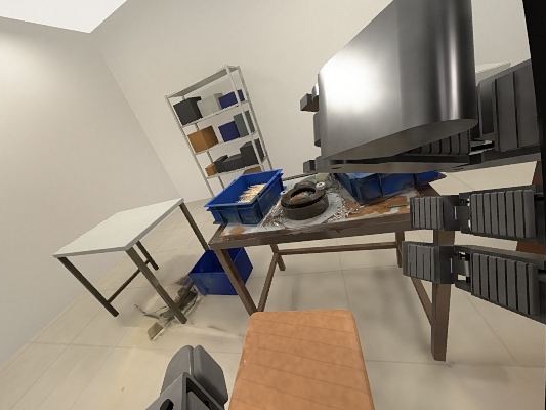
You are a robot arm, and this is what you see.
Prompt: Tell me how far into the scene the blue crate at x=249, y=212 sits, measured from the camera.
Response: around 0.95 m

Prompt: quick q: the spot at pixel x=300, y=299 farther from cam than the spot at pixel x=384, y=388? Write 1 for yes and 0 for no.
Response: 1

Prompt: I'm trying to tell which is farther from the camera, the spot at pixel x=308, y=224 or the spot at pixel x=341, y=51.
Response: the spot at pixel x=308, y=224

Prompt: Need depth of the spot at pixel x=355, y=261 from the camera.
Response: around 1.65 m

Prompt: Guess how far the spot at pixel x=371, y=236 is from the lens.
Response: around 1.84 m

Prompt: i need the depth for the spot at pixel x=258, y=276
Response: around 1.79 m

Prompt: Can you estimate how far the spot at pixel x=384, y=388 is from the blue crate at x=249, y=212?
Response: around 0.99 m

